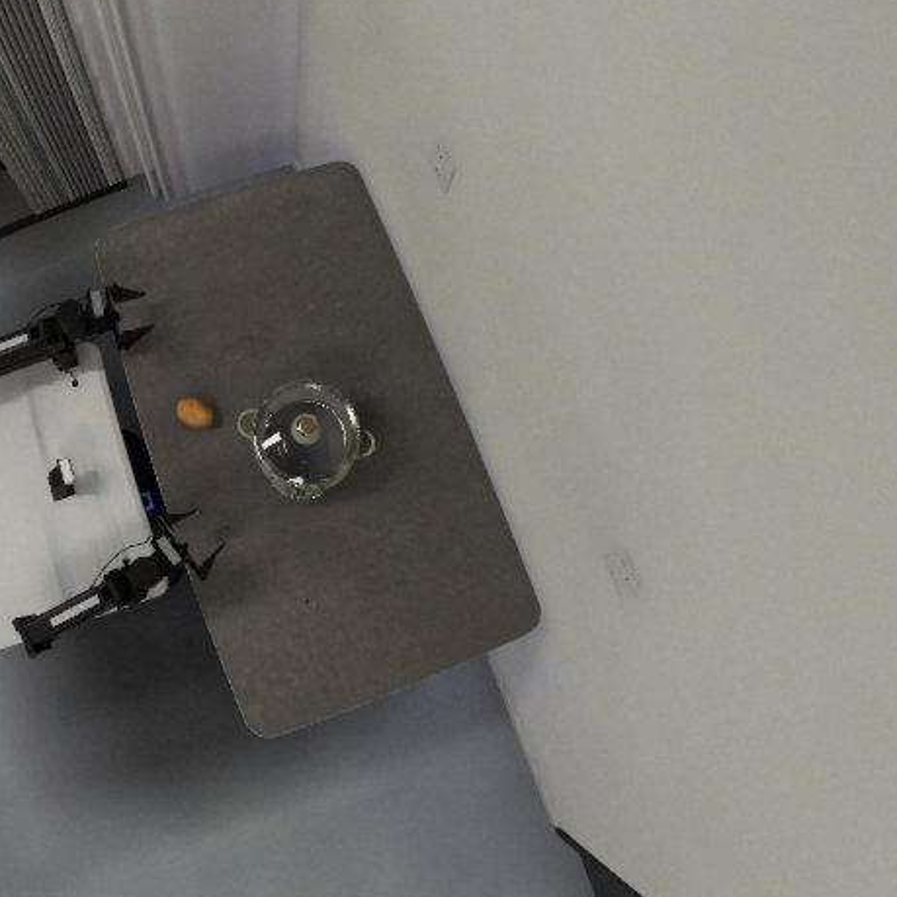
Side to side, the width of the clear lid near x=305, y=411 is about 0.24 metres.
